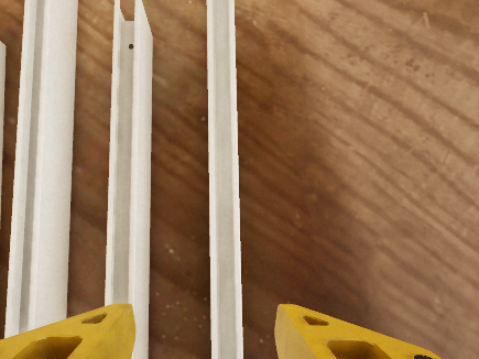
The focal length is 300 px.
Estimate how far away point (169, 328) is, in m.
0.214
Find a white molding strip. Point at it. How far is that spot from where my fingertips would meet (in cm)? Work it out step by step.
Where the fingertips would meet: at (204, 318), depth ~ 9.3 cm
White molding strip: at (220, 89), depth ~ 20.5 cm
Ahead = object depth - fingertip depth = 20.5 - 9.3 = 11.2 cm
Right of the fingertips ~ 1.1 cm
Down from the fingertips ~ -11.7 cm
Distance = sqrt(ahead**2 + right**2 + down**2) = sqrt(11.2**2 + 1.1**2 + (-11.7)**2) = 16.2 cm
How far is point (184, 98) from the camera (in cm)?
23.5
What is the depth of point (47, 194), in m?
0.197
